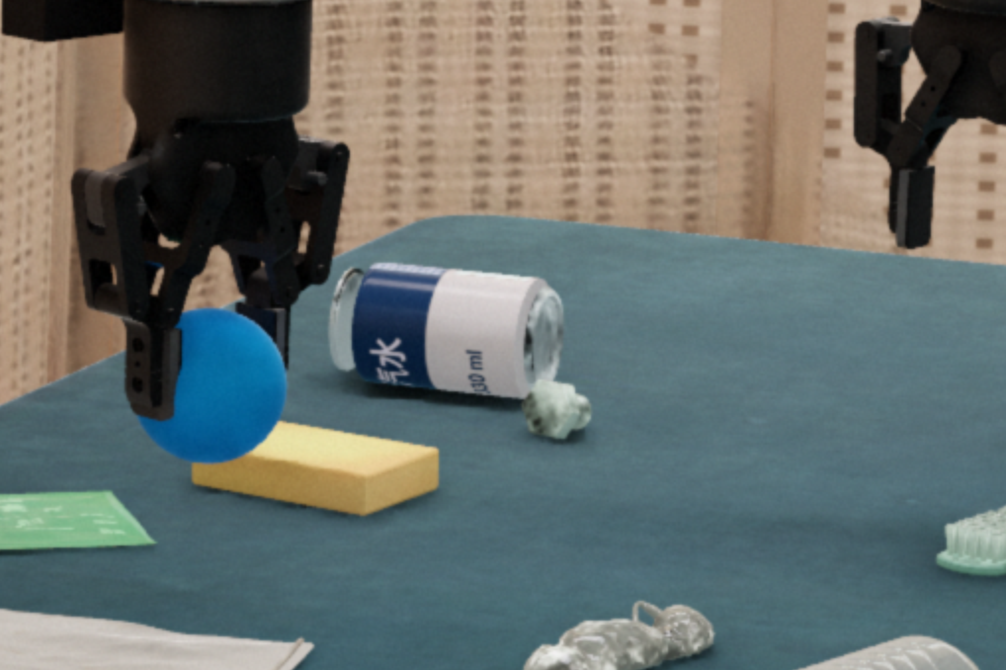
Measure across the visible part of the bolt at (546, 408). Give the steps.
Actual size ~ 3.7 cm
Opposite edges: (521, 404), (590, 415)
Size in the image = sqrt((590 - 521)**2 + (415 - 404)**2) = 70 px
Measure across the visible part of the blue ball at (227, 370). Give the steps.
Actual size ~ 6.1 cm
Opposite edges: (189, 461), (249, 320)
Size in the image = sqrt((249 - 189)**2 + (461 - 320)**2) = 153 px
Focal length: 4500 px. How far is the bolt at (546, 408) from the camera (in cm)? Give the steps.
Depth = focal length * actual size / size in the image = 4500 * 3.7 / 70 = 237.9 cm
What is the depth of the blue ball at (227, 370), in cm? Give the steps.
Depth = focal length * actual size / size in the image = 4500 * 6.1 / 153 = 179.4 cm
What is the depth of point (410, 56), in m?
2.951
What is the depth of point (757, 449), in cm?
226.4
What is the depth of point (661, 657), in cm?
186.6
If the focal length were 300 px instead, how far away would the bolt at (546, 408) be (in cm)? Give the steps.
Depth = focal length * actual size / size in the image = 300 * 3.7 / 70 = 15.9 cm
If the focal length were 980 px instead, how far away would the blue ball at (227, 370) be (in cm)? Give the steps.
Depth = focal length * actual size / size in the image = 980 * 6.1 / 153 = 39.1 cm
